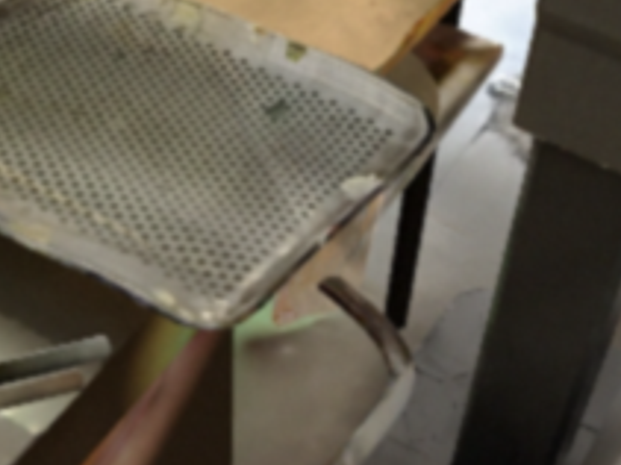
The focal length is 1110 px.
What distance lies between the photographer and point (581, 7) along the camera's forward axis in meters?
0.861

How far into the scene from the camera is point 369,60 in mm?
1031

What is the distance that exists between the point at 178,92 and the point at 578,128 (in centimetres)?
33.7

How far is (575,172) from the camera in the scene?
0.997 m

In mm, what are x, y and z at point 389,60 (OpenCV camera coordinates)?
(76, -162, 1046)

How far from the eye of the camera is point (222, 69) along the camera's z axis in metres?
0.941

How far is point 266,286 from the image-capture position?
2.478 feet

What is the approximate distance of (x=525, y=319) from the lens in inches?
45.00

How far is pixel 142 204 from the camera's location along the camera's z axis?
0.812 m

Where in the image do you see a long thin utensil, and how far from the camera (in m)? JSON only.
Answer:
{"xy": [45, 387], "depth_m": 0.556}

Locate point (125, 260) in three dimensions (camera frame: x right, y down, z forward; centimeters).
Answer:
(-12.3, 1.9, 76.8)

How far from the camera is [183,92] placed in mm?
915

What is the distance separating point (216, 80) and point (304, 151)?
112mm

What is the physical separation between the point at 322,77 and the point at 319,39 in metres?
0.128

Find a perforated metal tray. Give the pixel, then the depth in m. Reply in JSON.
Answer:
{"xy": [133, 57], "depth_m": 0.946}
